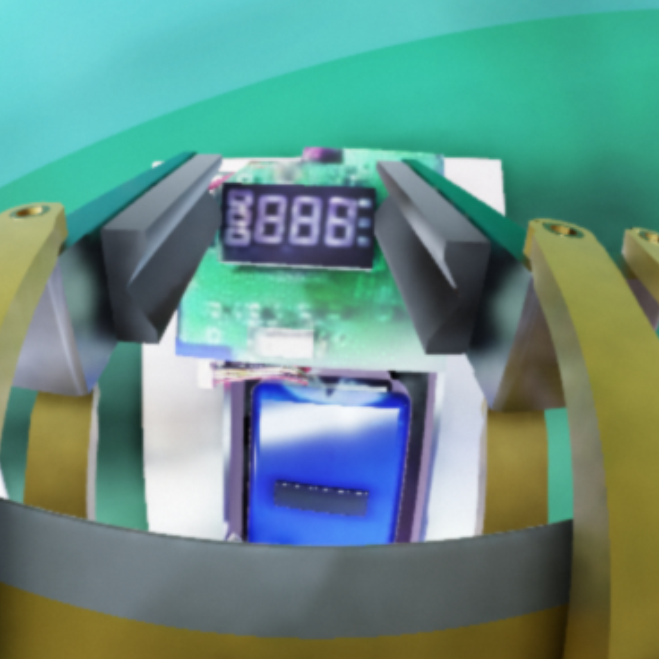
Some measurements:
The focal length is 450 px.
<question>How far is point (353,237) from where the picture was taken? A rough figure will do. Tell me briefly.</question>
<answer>Point (353,237) is at a depth of 0.13 m.</answer>
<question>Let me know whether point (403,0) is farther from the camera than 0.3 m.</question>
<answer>No.</answer>
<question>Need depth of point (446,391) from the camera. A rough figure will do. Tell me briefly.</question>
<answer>Looking through the camera, point (446,391) is about 0.22 m away.</answer>
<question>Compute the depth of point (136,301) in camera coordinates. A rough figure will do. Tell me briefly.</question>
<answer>The camera is separated from point (136,301) by 0.07 m.</answer>
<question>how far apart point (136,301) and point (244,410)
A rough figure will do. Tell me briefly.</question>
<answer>The distance separating point (136,301) and point (244,410) is roughly 0.17 m.</answer>
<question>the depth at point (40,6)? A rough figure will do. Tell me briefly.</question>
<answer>The estimated depth of point (40,6) from the camera is 0.23 m.</answer>
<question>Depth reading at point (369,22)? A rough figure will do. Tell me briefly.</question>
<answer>The estimated depth of point (369,22) from the camera is 0.22 m.</answer>
